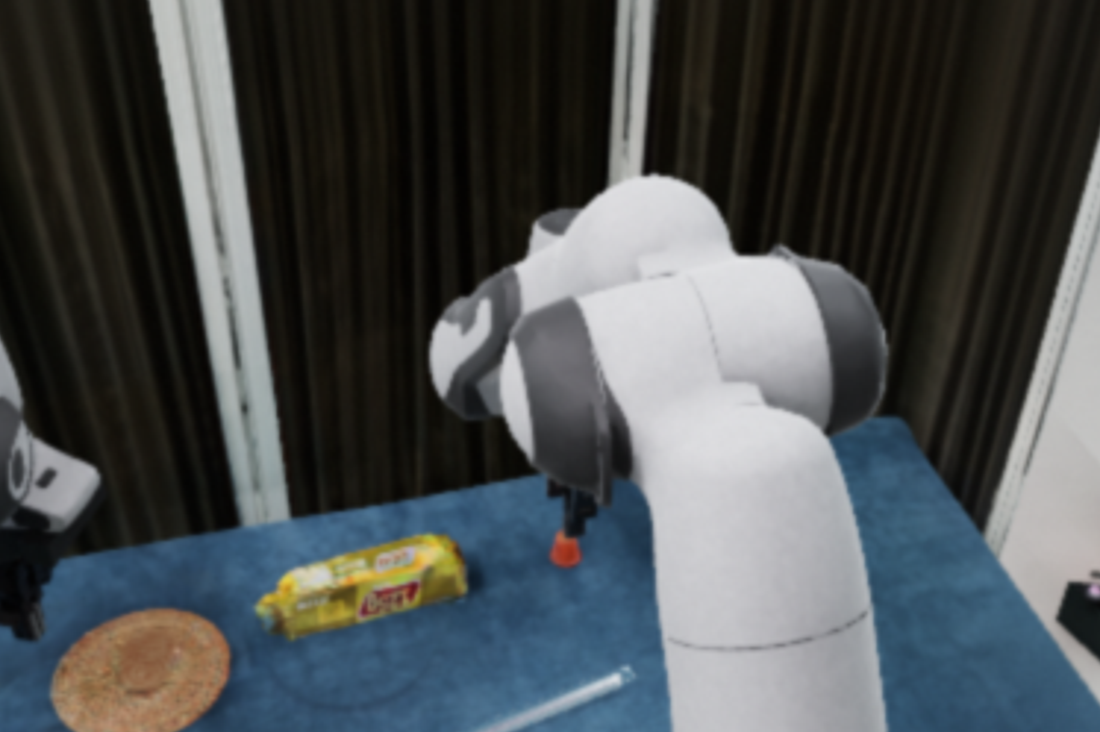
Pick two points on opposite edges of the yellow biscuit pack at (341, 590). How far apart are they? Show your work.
Physical size ≈ 19.7 cm
Endpoints: (256, 610), (464, 563)
Size in the image = sqrt((464 - 256)^2 + (610 - 563)^2) = 213 px
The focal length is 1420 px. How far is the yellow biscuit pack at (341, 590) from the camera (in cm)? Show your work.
Depth = focal length * physical size / size in the image = 1420 * 19.7 / 213 = 131.3 cm
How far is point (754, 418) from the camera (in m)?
0.71
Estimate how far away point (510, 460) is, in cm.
178.3
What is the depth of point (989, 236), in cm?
155.4
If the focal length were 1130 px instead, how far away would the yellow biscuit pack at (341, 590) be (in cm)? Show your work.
Depth = focal length * physical size / size in the image = 1130 * 19.7 / 213 = 104.5 cm
